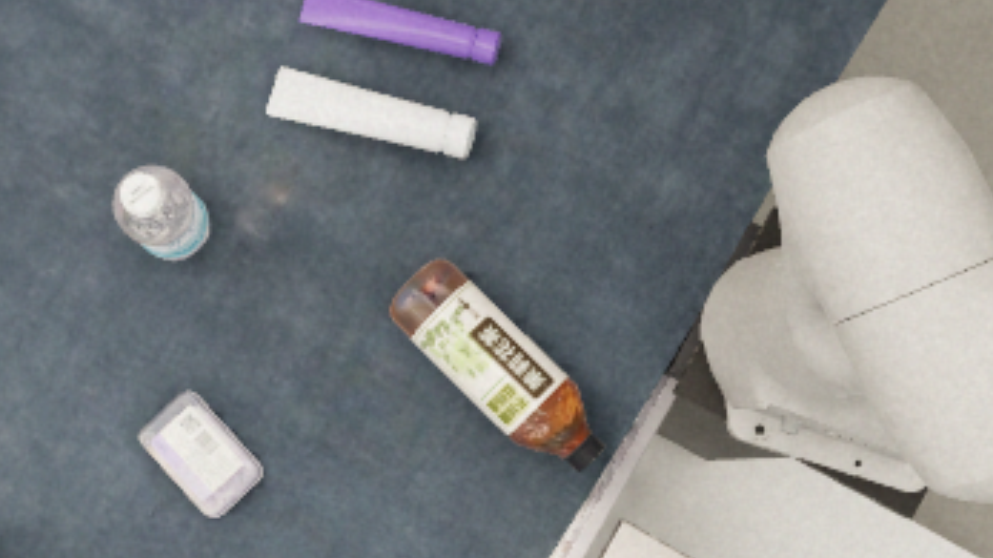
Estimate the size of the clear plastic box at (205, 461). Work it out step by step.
Physical span ≈ 9.5 cm
Endpoints: (160, 410), (238, 497)
Span in the image = sqrt((238 - 160)^2 + (497 - 410)^2) = 117 px
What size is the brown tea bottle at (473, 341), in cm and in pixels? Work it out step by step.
Physical span ≈ 18.4 cm
Endpoints: (409, 277), (577, 445)
Span in the image = sqrt((577 - 409)^2 + (445 - 277)^2) = 238 px
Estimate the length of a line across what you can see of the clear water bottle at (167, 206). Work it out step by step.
Physical span ≈ 5.8 cm
Endpoints: (135, 239), (188, 186)
Span in the image = sqrt((188 - 135)^2 + (239 - 186)^2) = 75 px
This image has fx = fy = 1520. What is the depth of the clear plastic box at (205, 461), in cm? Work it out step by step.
Depth = focal length * physical span / span in the image = 1520 * 9.5 / 117 = 123.4 cm
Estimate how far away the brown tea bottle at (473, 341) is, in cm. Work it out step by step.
Depth = focal length * physical span / span in the image = 1520 * 18.4 / 238 = 117.5 cm
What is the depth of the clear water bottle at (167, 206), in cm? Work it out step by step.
Depth = focal length * physical span / span in the image = 1520 * 5.8 / 75 = 117.5 cm
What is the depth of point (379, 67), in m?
1.286
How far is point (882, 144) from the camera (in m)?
0.844
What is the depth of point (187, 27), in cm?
130.8
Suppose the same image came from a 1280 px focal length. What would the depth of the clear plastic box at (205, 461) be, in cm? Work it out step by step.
Depth = focal length * physical span / span in the image = 1280 * 9.5 / 117 = 103.9 cm
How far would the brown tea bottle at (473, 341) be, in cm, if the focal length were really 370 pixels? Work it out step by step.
Depth = focal length * physical span / span in the image = 370 * 18.4 / 238 = 28.6 cm
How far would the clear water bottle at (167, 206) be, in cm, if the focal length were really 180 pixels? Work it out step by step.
Depth = focal length * physical span / span in the image = 180 * 5.8 / 75 = 13.9 cm
